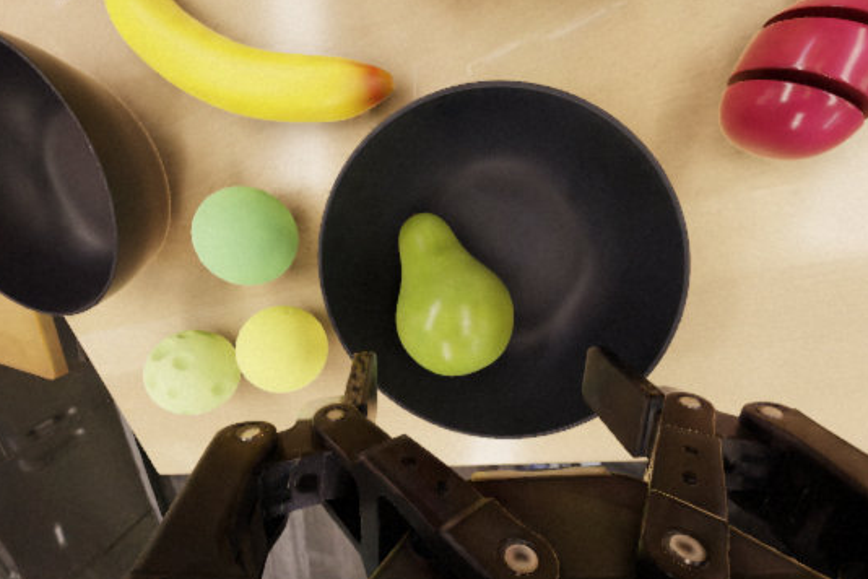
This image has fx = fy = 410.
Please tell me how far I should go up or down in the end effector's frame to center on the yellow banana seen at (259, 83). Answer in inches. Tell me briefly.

It's 4.5 inches up in the gripper's frame.

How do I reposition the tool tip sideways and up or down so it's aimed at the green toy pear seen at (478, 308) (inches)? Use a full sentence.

The lateral and vertical move bringing the gripper in line with the green toy pear seen at (478, 308) is 0.4 inches to the right and 0.3 inches up.

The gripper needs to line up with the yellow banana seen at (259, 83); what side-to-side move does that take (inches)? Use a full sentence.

I need to move sideways to line up with the yellow banana seen at (259, 83), and the move is 3.9 inches to the left.

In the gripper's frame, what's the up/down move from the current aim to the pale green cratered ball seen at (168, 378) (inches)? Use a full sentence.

In the gripper's frame, the pale green cratered ball seen at (168, 378) sits relative to its pointing line, up or down, at 2.5 inches down.

